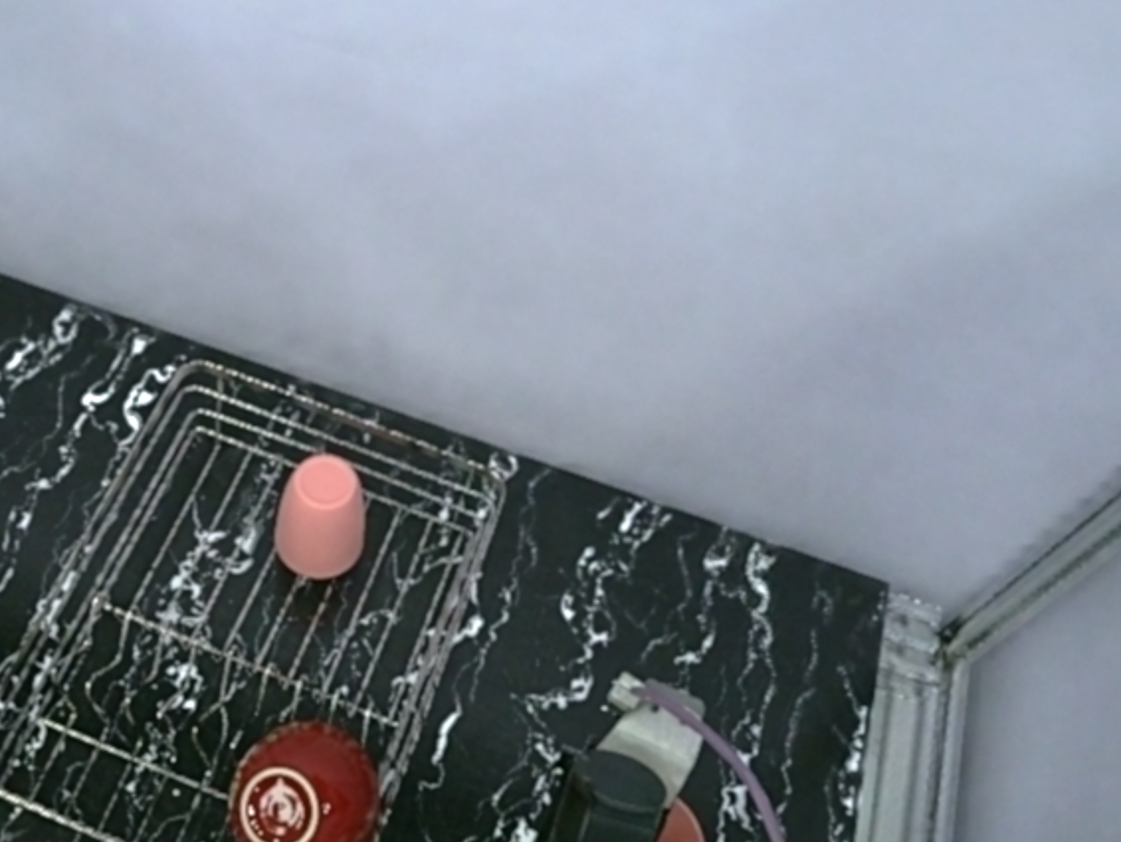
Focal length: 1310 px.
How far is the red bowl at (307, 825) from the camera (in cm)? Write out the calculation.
Actual size ≈ 11.3 cm
Edge pixels: (229, 799), (379, 799)
Size in pixels = 379 − 229 = 150 px
Depth = focal length × actual size ÷ size in pixels = 1310 × 11.3 ÷ 150 = 98.7 cm
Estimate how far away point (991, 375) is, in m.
1.006
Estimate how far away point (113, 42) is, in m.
1.016
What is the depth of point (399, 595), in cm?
117.9
